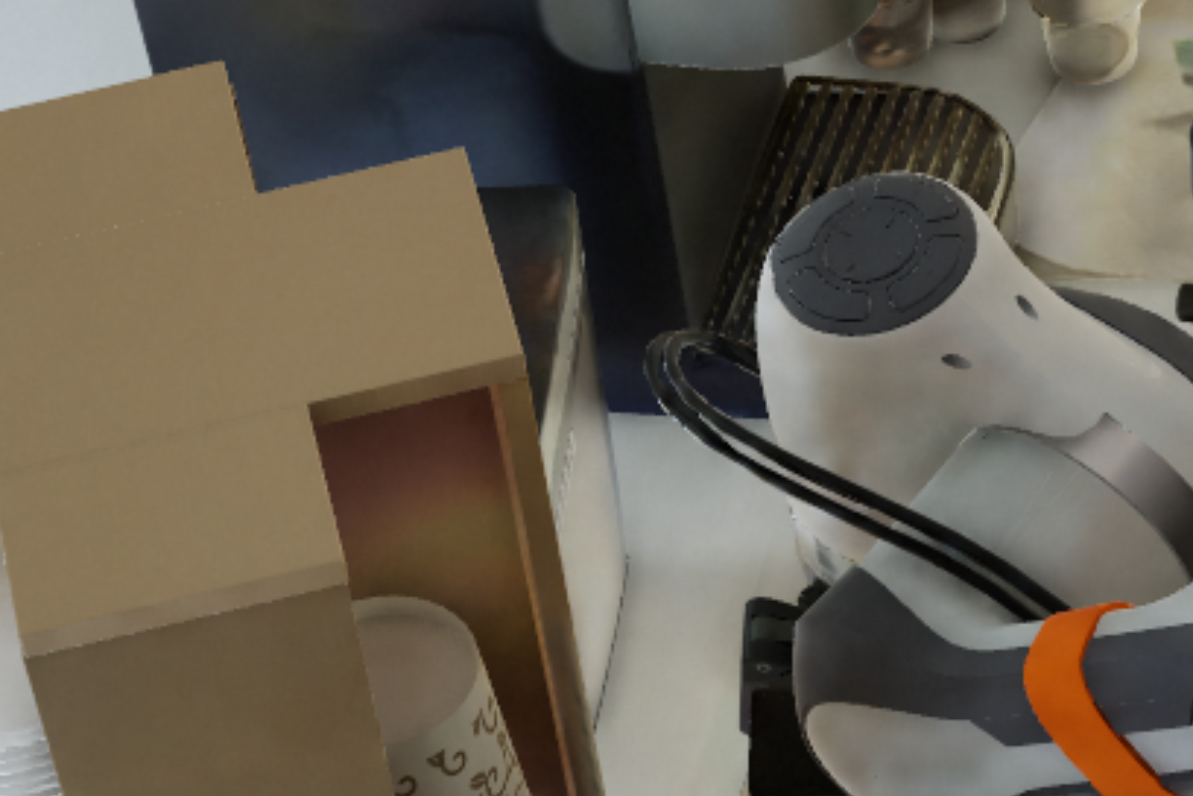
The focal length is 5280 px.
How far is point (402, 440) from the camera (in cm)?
158.9
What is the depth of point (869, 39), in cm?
242.2
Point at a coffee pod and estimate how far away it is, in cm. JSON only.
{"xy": [957, 19], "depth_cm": 243.0}
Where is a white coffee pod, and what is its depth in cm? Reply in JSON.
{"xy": [1095, 7], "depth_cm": 237.2}
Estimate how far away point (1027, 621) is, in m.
1.661
